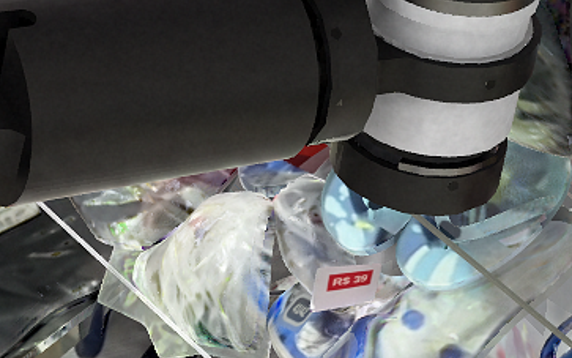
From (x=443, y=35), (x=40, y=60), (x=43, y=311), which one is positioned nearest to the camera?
(x=40, y=60)

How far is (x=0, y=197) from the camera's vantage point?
1.142 metres

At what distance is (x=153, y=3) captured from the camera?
1138mm

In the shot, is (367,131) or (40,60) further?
(367,131)

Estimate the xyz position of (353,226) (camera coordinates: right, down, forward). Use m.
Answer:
(0.043, 0.030, 1.864)

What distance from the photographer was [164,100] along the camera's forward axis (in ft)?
3.700

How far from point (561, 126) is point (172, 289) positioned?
16.98 inches

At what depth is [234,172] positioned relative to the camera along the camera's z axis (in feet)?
6.370

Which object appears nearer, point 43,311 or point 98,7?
point 98,7

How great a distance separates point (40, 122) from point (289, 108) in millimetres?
107

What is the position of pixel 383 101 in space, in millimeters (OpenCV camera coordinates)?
(40, -32, 1214)

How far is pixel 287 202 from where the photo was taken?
1.886 metres

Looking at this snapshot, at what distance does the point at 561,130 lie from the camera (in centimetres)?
155.7

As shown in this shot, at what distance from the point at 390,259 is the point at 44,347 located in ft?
1.623

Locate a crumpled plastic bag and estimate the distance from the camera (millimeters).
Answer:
[216,290], 1889 millimeters

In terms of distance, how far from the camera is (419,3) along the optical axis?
118.3 cm

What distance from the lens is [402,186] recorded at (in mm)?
1230

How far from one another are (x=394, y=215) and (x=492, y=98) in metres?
0.657
